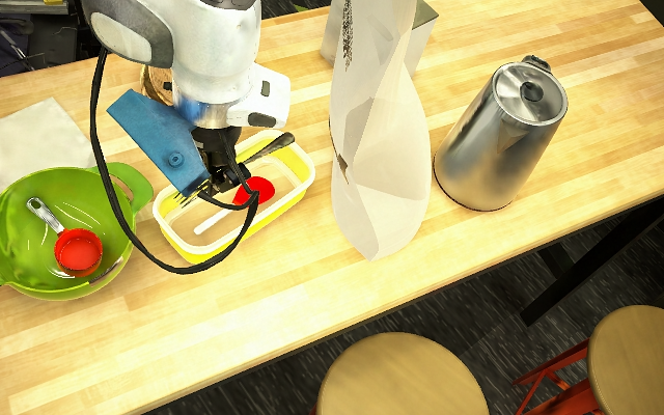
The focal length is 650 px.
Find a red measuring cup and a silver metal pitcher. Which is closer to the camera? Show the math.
Red measuring cup: at (86, 249), depth ~ 91.8 cm
Silver metal pitcher: at (489, 174), depth ~ 101.3 cm
Comparison: 91.8 < 101.3
Closer: red measuring cup
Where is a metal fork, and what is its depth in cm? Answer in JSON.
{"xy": [266, 150], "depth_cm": 94.5}
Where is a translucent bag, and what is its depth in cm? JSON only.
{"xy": [369, 105], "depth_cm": 75.6}
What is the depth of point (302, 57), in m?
1.205
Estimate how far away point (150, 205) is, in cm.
99.0
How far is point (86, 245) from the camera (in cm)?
92.1
